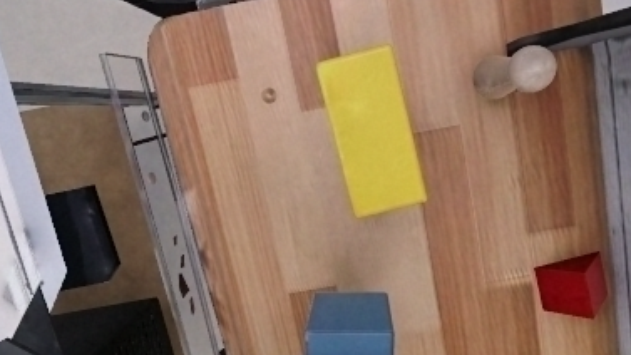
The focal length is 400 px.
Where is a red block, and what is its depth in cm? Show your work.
Pixel: (576, 287)
Edges: (540, 296), (605, 283)
Span in pixels = sqrt((605 - 540)^2 + (296 - 283)^2) = 66 px
True span: about 3.8 cm
Depth = focal length * true span / span in pixels = 400 * 3.8 / 66 = 23.0 cm
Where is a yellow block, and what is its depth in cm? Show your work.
Pixel: (370, 102)
Edges: (353, 53), (392, 210)
Span in pixels = sqrt((392 - 353)^2 + (210 - 53)^2) = 162 px
True span: about 5.9 cm
Depth = focal length * true span / span in pixels = 400 * 5.9 / 162 = 14.6 cm
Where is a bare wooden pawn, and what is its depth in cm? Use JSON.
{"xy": [533, 59], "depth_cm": 16.8}
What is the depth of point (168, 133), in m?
0.234
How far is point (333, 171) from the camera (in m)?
0.237
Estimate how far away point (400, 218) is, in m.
0.241
